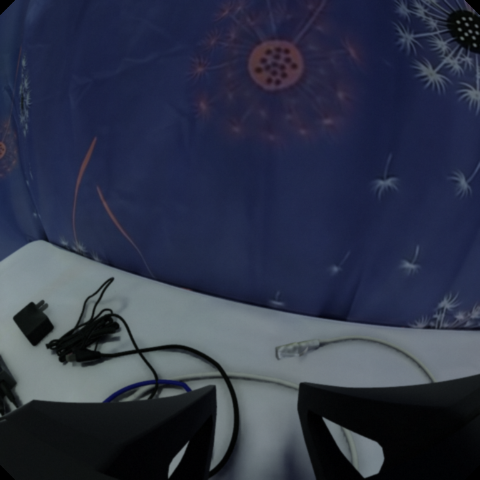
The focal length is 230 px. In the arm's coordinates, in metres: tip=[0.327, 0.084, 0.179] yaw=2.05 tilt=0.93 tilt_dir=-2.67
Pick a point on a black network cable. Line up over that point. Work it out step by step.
Black network cable: at (228, 456)
Going straight down, the gripper lands at: (248, 439)
Error right in the image ≈ -0.015 m
Error up in the image ≈ -0.017 m
Image right, in the arm's axes = (cos(yaw), sin(yaw)) = (cos(2.05), sin(2.05)) = (-0.461, 0.887)
Image up, in the arm's axes = (-sin(yaw), cos(yaw)) = (-0.887, -0.461)
Move = error right × image right + error up × image up = -0.015 × (-0.461, 0.887) + (-0.017) × (-0.887, -0.461) = (0.022, -0.005) m
Target = tip + move = (0.327, 0.084) + (0.022, -0.005) = (0.349, 0.079) m
Distance to move = √(0.022² + (-0.005)²) = 0.023 m
Lined up already (within 0.02 m)? 0.023 ≥ 0.02, so no
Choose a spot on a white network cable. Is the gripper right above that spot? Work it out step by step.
White network cable: at (394, 346)
Going straight down, the gripper lands at: (248, 439)
Error right in the image ≈ 0.157 m
Error up in the image ≈ 0.070 m
Image right, in the arm's axes = (cos(yaw), sin(yaw)) = (cos(2.05), sin(2.05)) = (-0.461, 0.887)
Image up, in the arm's axes = (-sin(yaw), cos(yaw)) = (-0.887, -0.461)
Move = error right × image right + error up × image up = 0.157 × (-0.461, 0.887) + 0.070 × (-0.887, -0.461) = (-0.134, 0.107) m
Target = tip + move = (0.327, 0.084) + (-0.134, 0.107) = (0.193, 0.191) m
Distance to move = √((-0.134)² + 0.107²) = 0.171 m
Lined up (within 0.02 m)? 0.171 ≥ 0.02, so no
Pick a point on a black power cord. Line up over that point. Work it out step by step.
Black power cord: at (155, 388)
Going straight down, the gripper lands at: (248, 439)
Error right in the image ≈ -0.076 m
Error up in the image ≈ 0.036 m
Image right, in the arm's axes = (cos(yaw), sin(yaw)) = (cos(2.05), sin(2.05)) = (-0.461, 0.887)
Image up, in the arm's axes = (-sin(yaw), cos(yaw)) = (-0.887, -0.461)
Move = error right × image right + error up × image up = -0.076 × (-0.461, 0.887) + 0.036 × (-0.887, -0.461) = (0.003, -0.084) m
Target = tip + move = (0.327, 0.084) + (0.003, -0.084) = (0.330, 0.000) m
Distance to move = √(0.003² + (-0.084)²) = 0.084 m
Lined up already (within 0.02 m)? 0.084 ≥ 0.02, so no
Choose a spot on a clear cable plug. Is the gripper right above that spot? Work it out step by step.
Clear cable plug: at (297, 352)
Going straight down, the gripper lands at: (248, 439)
Error right in the image ≈ 0.046 m
Error up in the image ≈ 0.080 m
Image right, in the arm's axes = (cos(yaw), sin(yaw)) = (cos(2.05), sin(2.05)) = (-0.461, 0.887)
Image up, in the arm's axes = (-sin(yaw), cos(yaw)) = (-0.887, -0.461)
Move = error right × image right + error up × image up = 0.046 × (-0.461, 0.887) + 0.080 × (-0.887, -0.461) = (-0.092, 0.004) m
Target = tip + move = (0.327, 0.084) + (-0.092, 0.004) = (0.235, 0.088) m
Distance to move = √((-0.092)² + 0.004²) = 0.092 m
Lined up (within 0.02 m)? 0.092 ≥ 0.02, so no
